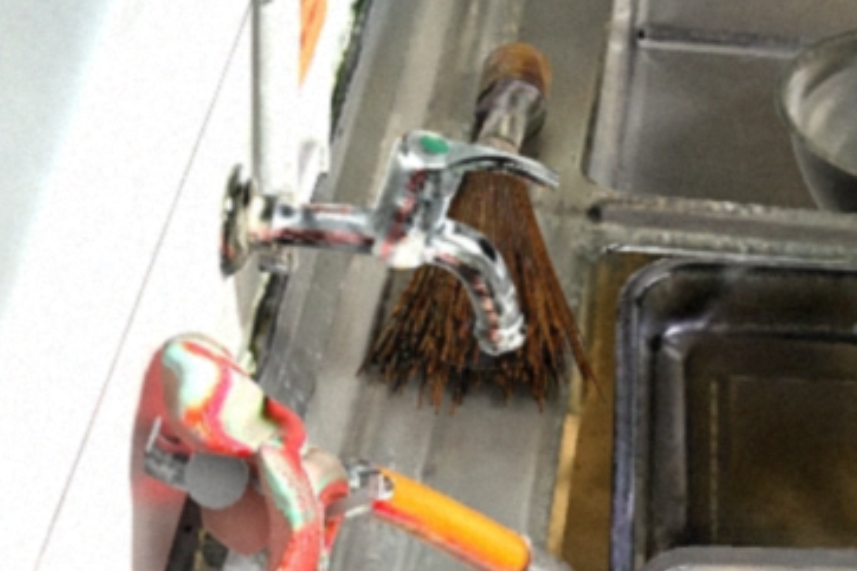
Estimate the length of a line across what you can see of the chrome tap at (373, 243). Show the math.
Actual span ≈ 12.2 cm
Opposite edges: (222, 199), (513, 284)
Span in the image = √((513 − 222)² + (284 − 199)²) = 303 px
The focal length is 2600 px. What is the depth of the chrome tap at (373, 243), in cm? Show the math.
Depth = focal length × actual span ÷ span in the image = 2600 × 12.2 ÷ 303 = 104.7 cm
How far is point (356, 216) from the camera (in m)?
1.036
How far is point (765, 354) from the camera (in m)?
1.392
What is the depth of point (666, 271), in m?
1.384
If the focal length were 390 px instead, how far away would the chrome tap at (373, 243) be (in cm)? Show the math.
Depth = focal length × actual span ÷ span in the image = 390 × 12.2 ÷ 303 = 15.7 cm
